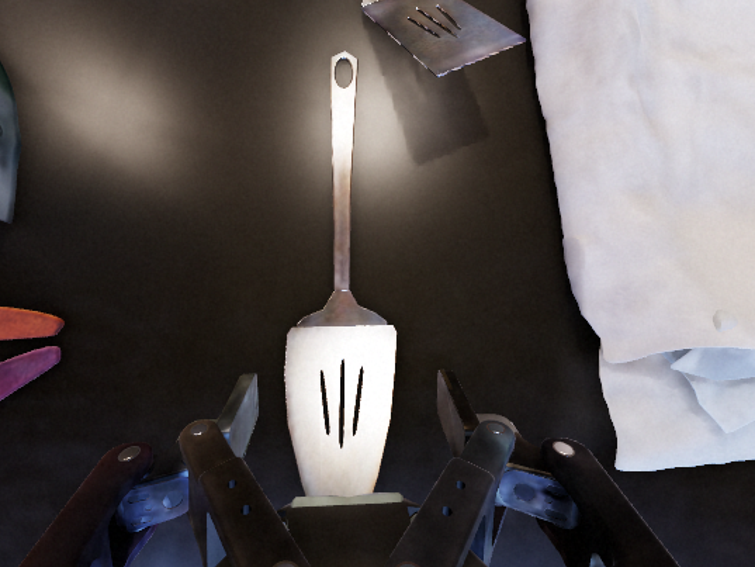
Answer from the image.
Q: Sideways, where's point (598, 255) compared to the fingertips?
A: Right: 13.3 centimeters
Q: What is the two-direction offset between the gripper axis and point (728, 155)?
A: Right: 23.0 centimeters, up: 10.7 centimeters
Q: Along the approach direction, how far is point (598, 255) past the fingertips?
A: 2.9 centimeters
Q: how far ahead along the gripper direction is point (728, 155)
A: 6.4 centimeters
